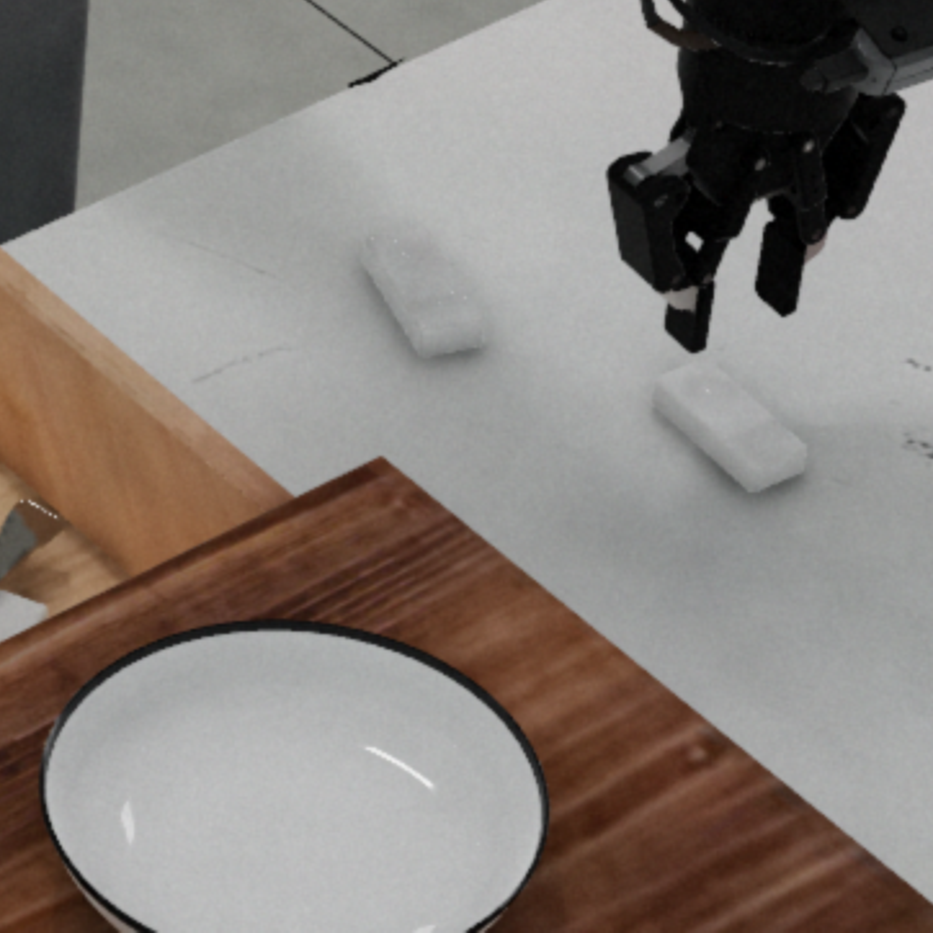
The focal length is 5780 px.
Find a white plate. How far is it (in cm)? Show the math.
Location: (434, 810)
Endpoints: (38, 775), (543, 775)
Span in pixels = 543 - 38 = 505 px
Actual span ≈ 17.7 cm
Depth = focal length * actual span / span in pixels = 5780 * 17.7 / 505 = 202.6 cm
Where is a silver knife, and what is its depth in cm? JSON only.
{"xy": [11, 550], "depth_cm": 225.9}
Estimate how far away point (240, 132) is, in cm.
344.4
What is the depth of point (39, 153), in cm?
272.9
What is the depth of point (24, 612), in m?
2.241
